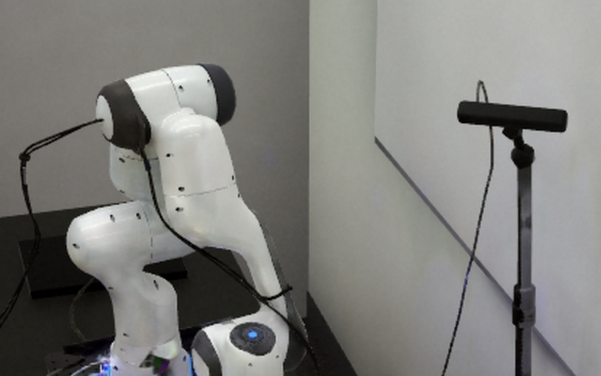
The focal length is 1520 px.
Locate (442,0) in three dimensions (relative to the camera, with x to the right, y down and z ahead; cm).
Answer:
(29.3, -38.8, 313.8)

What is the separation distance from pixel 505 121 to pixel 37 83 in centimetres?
196.2

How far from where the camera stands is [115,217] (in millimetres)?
2523

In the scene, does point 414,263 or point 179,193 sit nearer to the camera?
point 179,193

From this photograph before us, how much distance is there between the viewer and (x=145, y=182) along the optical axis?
2.448 meters

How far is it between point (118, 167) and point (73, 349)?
0.513 metres

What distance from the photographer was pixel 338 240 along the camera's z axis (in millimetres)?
4144

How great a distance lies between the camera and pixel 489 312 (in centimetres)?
307.7

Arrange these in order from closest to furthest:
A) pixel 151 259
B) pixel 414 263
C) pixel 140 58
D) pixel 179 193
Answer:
pixel 179 193 < pixel 151 259 < pixel 414 263 < pixel 140 58

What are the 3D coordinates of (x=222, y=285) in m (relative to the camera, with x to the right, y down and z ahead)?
(-0.167, 0.209, 3.266)

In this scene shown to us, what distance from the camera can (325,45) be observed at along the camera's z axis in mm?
4056

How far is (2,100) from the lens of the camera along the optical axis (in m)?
4.050

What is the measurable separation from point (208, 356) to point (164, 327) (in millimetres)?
366

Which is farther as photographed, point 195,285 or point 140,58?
point 140,58

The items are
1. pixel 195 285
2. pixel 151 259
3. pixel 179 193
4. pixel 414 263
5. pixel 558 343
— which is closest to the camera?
pixel 179 193

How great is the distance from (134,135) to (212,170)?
134 mm

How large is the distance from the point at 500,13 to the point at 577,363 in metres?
0.667

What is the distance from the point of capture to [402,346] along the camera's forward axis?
144.85 inches

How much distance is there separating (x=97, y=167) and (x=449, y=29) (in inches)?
55.88

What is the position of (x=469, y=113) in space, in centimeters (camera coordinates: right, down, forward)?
(26.9, -11.8, 241.3)

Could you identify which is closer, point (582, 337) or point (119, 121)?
point (119, 121)

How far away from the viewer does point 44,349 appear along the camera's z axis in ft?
9.935

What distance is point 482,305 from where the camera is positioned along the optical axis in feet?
10.212
